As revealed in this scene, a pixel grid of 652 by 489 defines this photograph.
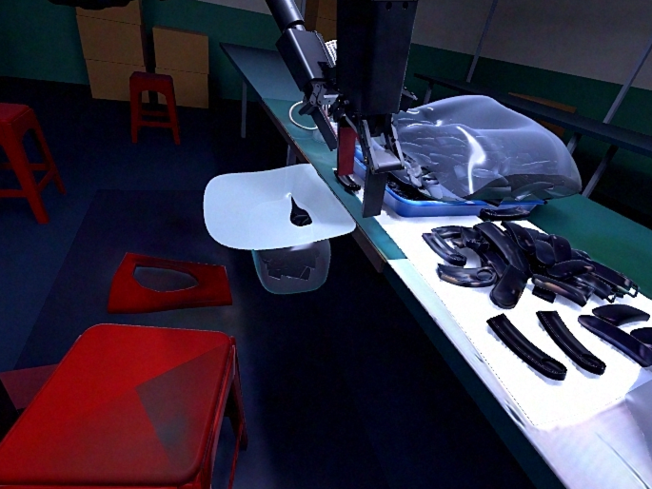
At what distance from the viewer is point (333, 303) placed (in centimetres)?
146.5

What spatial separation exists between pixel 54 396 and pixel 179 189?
1754 mm

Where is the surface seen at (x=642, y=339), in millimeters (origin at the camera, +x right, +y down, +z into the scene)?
(353, 105, 375)

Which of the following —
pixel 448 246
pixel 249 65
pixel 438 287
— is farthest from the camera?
pixel 249 65

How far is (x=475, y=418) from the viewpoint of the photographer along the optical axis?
1111mm

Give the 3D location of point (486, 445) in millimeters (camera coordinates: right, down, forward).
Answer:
(489, 611, 1039)

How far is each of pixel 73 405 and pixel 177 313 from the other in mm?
795

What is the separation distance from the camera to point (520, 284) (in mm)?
413

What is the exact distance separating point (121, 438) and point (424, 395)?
3.072 ft

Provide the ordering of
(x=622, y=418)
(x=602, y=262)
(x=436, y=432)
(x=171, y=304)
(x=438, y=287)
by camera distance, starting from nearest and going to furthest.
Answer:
(x=622, y=418), (x=438, y=287), (x=602, y=262), (x=436, y=432), (x=171, y=304)

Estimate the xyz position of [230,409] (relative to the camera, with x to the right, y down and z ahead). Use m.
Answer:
(-0.231, 0.401, 0.848)

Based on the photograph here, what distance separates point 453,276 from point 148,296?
121.2 centimetres

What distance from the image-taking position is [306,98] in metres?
0.61

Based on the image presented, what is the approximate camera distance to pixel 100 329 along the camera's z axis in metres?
0.63

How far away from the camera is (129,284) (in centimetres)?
134.1

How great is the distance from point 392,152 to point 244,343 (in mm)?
1039

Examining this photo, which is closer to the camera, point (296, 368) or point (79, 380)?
point (79, 380)

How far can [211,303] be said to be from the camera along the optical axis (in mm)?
1339

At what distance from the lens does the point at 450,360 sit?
35.6 cm

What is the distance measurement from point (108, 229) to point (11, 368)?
0.77 metres

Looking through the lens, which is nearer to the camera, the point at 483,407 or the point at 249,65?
the point at 483,407

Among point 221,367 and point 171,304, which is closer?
point 221,367

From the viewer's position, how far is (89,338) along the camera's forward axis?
616mm
